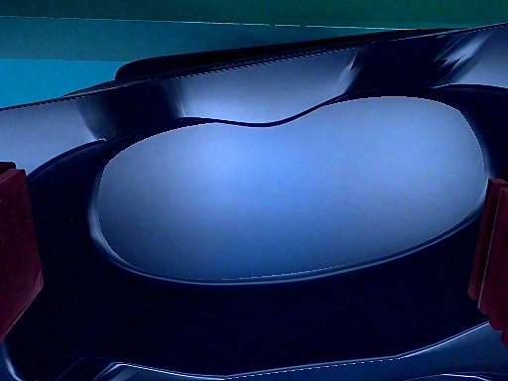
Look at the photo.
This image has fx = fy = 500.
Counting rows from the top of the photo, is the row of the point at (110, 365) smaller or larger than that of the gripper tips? Larger.
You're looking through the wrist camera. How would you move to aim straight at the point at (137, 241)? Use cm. Left: 5.2 cm; down: 6.0 cm.
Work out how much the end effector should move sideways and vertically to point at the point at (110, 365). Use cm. Left: 5.1 cm; down: 8.4 cm.
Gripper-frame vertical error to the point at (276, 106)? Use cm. Up: 0.5 cm.
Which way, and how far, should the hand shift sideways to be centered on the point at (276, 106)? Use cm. Right: 0.5 cm.
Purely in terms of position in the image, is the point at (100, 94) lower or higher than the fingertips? Higher.
